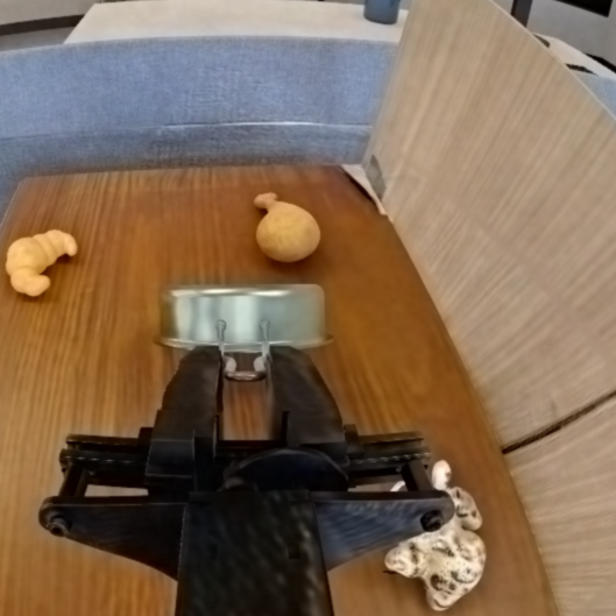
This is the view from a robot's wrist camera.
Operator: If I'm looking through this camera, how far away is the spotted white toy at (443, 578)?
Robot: 191 mm
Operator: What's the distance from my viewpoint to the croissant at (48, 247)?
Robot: 310 mm
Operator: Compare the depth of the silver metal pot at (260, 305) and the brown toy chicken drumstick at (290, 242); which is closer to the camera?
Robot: The silver metal pot
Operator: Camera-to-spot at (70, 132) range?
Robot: 428 mm
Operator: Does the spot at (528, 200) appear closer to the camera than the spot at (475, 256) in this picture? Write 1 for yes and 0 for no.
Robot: 1
